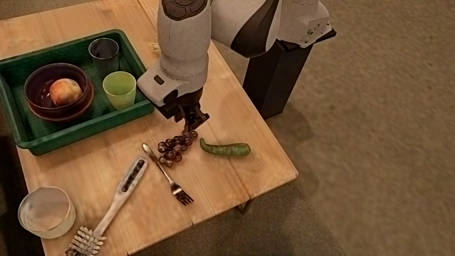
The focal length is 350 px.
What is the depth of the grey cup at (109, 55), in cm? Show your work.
Real size: about 7.1 cm
Edges: (93, 62), (119, 51)
Size in the image = sqrt((119 - 93)^2 + (62 - 51)^2) = 28 px
Depth = focal length * real size / size in the image = 350 * 7.1 / 28 = 88.8 cm
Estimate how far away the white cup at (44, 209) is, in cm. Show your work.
Real size: about 10.6 cm
Edges: (34, 189), (58, 236)
Size in the image = sqrt((58 - 34)^2 + (236 - 189)^2) = 53 px
Depth = focal length * real size / size in the image = 350 * 10.6 / 53 = 70.0 cm
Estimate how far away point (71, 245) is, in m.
0.708
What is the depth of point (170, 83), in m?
0.608
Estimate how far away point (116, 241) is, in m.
0.742
